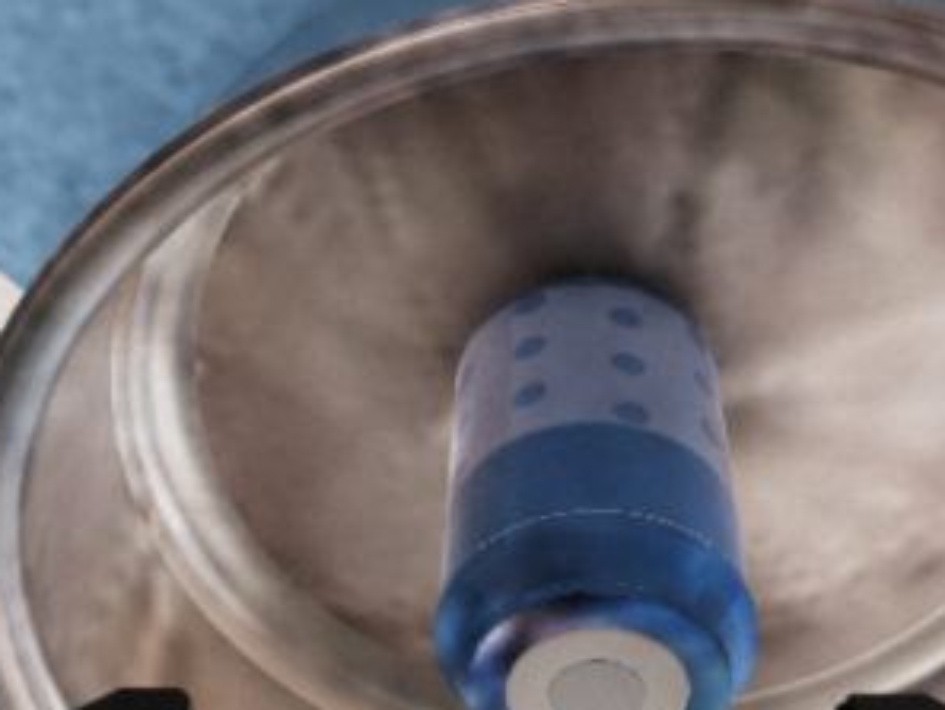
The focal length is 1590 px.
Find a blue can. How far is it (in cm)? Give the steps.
Pixel: (548, 520)
Edge pixels: (445, 526), (737, 526)
Apparent span = 737 - 445 = 292 px
Physical span ≈ 2.0 cm
Distance = focal length * physical span / apparent span = 1590 * 2.0 / 292 = 10.9 cm
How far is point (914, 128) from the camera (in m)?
0.120
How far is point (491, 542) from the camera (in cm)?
10.4
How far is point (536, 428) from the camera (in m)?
0.111
